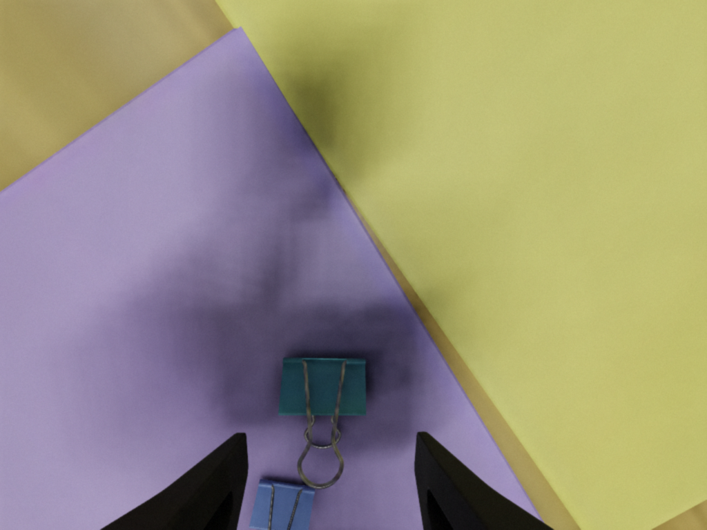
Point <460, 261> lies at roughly 5 in from the camera.
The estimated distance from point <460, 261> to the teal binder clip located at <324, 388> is 3 in.
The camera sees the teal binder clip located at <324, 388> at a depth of 5 in.
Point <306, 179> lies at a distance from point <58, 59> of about 3 in.
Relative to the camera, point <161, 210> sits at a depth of 5 in.
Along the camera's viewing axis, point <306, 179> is 5 in out.
